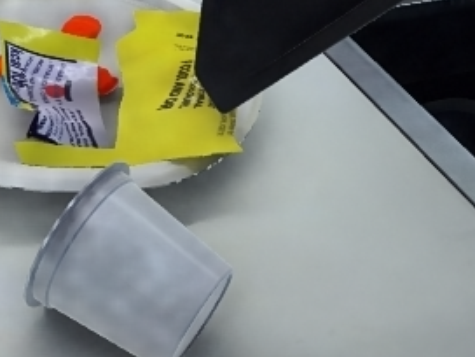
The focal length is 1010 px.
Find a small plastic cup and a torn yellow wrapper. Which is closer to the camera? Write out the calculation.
Small plastic cup: pixel (107, 258), depth ≈ 27.0 cm
Torn yellow wrapper: pixel (32, 72), depth ≈ 37.7 cm
Compare the depths: 27.0 < 37.7
Closer to the camera: small plastic cup
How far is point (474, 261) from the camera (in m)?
0.335
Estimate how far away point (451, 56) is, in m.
0.504
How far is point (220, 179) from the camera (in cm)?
35.8
